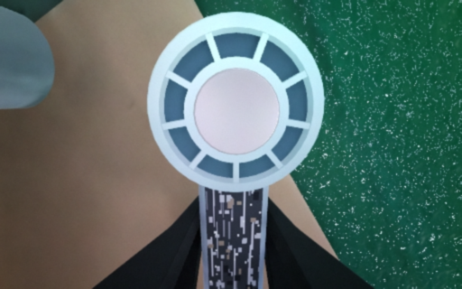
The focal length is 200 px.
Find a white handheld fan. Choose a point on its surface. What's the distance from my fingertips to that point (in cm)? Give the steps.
Where the fingertips would meet: at (232, 203), depth ≈ 11.0 cm
White handheld fan: at (220, 132), depth ≈ 5.6 cm
Ahead = object depth - fingertip depth = 5.6 - 11.0 = -5.4 cm
Right of the fingertips ≈ -0.4 cm
Down from the fingertips ≈ -3.7 cm
Distance = √(ahead² + right² + down²) = √((-5.4)² + (-0.4)² + (-3.7)²) = 6.6 cm
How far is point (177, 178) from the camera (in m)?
0.16
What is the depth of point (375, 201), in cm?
18.5
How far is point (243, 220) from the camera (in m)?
0.09
